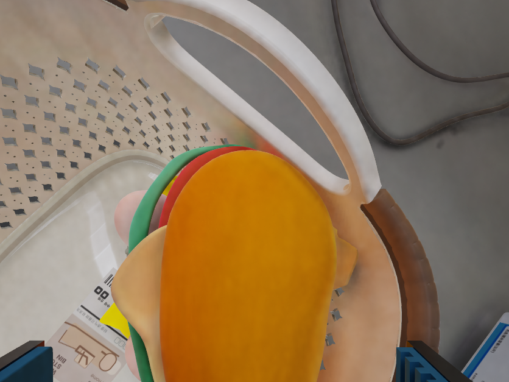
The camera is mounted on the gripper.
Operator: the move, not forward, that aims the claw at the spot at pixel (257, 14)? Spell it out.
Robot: eight millimetres right / one hundred millimetres up
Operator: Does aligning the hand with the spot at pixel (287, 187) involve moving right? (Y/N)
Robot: Y
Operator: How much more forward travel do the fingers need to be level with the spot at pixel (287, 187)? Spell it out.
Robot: thirty-two millimetres
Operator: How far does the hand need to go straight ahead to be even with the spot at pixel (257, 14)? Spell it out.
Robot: nineteen millimetres
